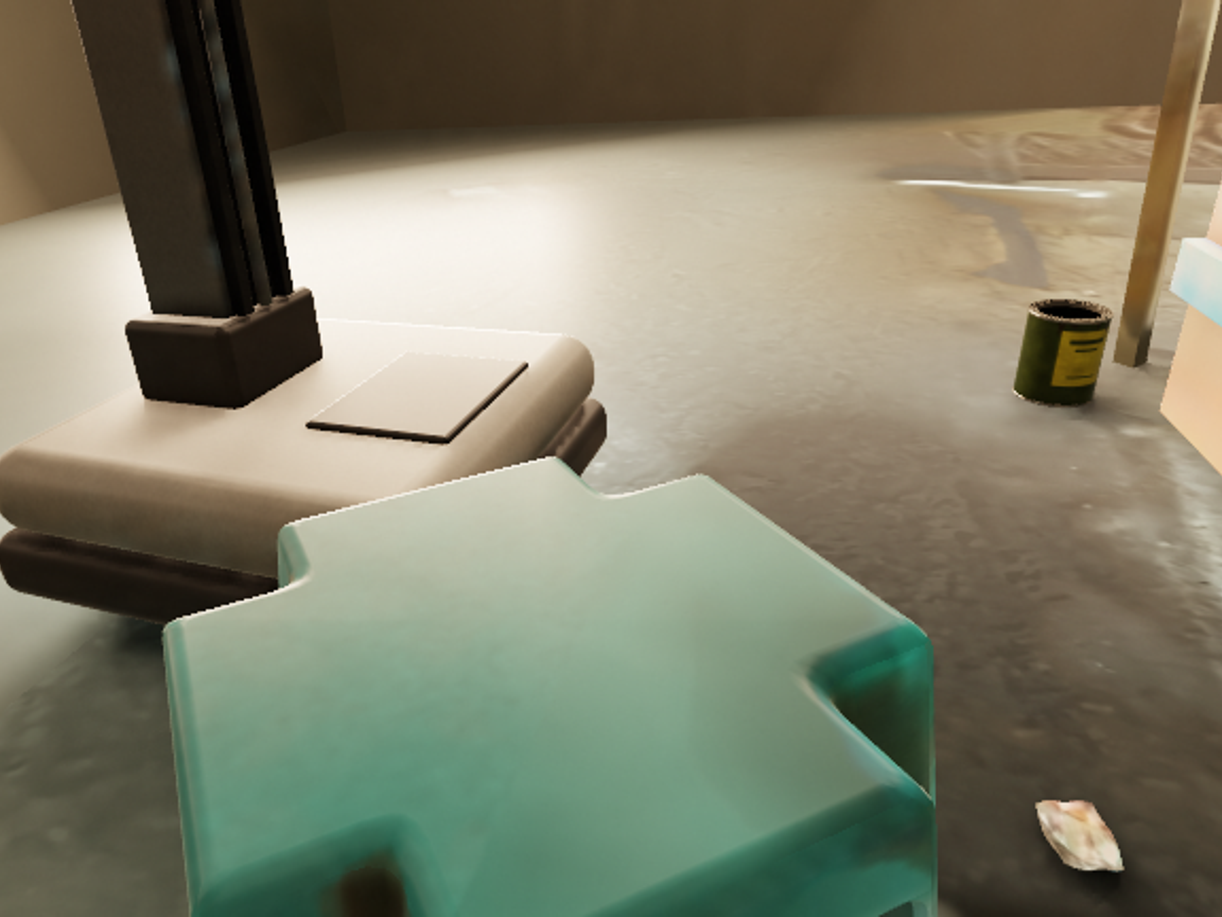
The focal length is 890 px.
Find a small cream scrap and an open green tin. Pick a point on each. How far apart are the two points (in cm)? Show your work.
Small cream scrap: pixel (1089, 831), depth ≈ 60.8 cm
Open green tin: pixel (1068, 340), depth ≈ 118.6 cm
Offset in the image plane ≈ 53.1 cm
Depth offset = 118.6 - 60.8 = 57.8 cm
Distance = √(offset in the image plane² + depth offset²) = √(53.1² + 57.8²) = 78.5 cm
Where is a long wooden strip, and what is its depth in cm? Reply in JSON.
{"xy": [1199, 41], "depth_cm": 118.1}
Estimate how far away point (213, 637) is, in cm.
34.0
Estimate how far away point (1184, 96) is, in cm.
120.5
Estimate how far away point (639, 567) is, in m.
0.365
